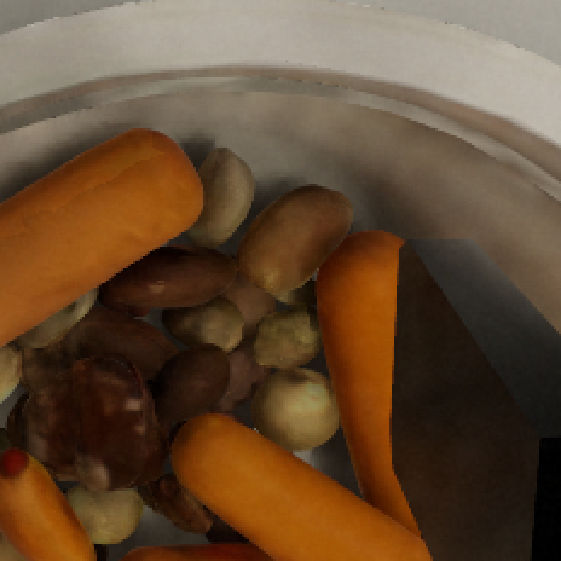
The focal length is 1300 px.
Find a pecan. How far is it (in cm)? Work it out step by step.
Pixel: (107, 450)
Edges: (29, 452), (154, 406)
Size in the image = √((154 - 29)² + (452 - 406)²) = 133 px
Actual size ≈ 2.0 cm
Depth = focal length · actual size / size in the image = 1300 · 2.0 / 133 = 19.5 cm
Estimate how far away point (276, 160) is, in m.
0.192
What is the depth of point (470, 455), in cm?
9.0
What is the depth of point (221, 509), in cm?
18.8
